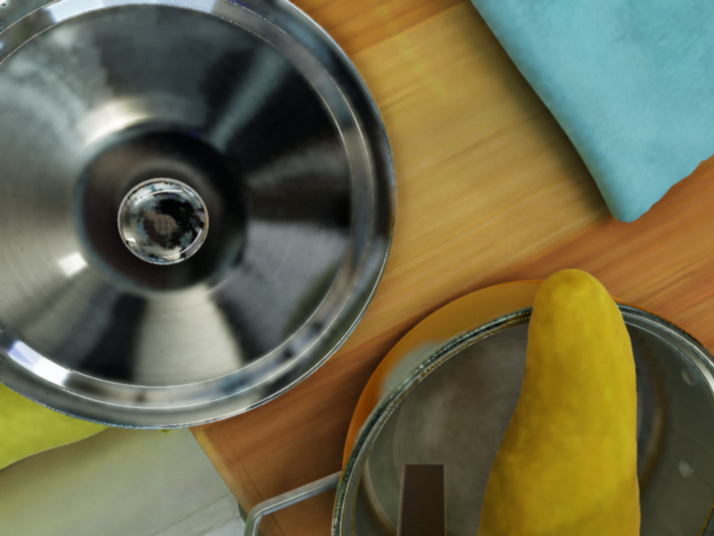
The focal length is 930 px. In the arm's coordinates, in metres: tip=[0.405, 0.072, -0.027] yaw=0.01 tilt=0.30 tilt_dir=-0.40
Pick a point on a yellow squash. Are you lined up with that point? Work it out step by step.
Yellow squash: pixel (569, 445)
Spot straight below the gripper: (552, 451)
Offset right in the picture: about 0.002 m
Offset up in the picture: about 0.002 m
Picture right, in the arm's axes = (cos(yaw), sin(yaw)) = (cos(0.01), sin(0.01)) = (1.000, 0.010)
Picture up, in the arm's axes = (-sin(yaw), cos(yaw)) = (-0.010, 1.000)
Move = offset right * picture right + offset up * picture up = 0.002 * (1.000, 0.010) + 0.002 * (-0.010, 1.000) = (0.002, 0.002) m
Goal = tip + move = (0.405, 0.072) + (0.002, 0.002) = (0.407, 0.074) m
Length of the move = sqrt(0.002^2 + 0.002^2) = 0.003 m
Lined up (within 0.02 m)? 0.003 < 0.02, so yes
